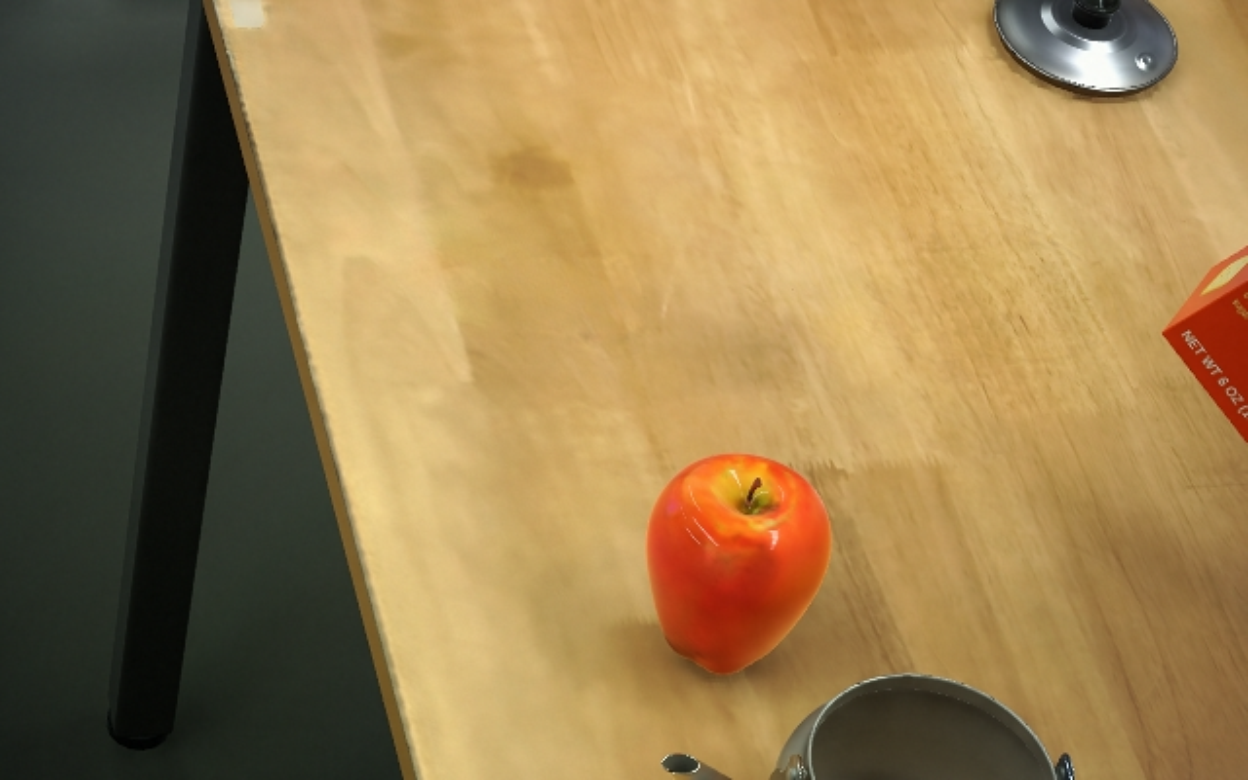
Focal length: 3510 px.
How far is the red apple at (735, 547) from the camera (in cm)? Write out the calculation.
True size ≈ 8.9 cm
Edge pixels: (681, 656), (778, 462)
Size in pixels = √((778 − 681)² + (656 − 462)²) = 217 px
Distance = focal length × true size / size in pixels = 3510 × 8.9 / 217 = 144.0 cm
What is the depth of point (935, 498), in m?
1.527
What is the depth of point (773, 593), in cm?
138.0
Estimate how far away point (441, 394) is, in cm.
151.8
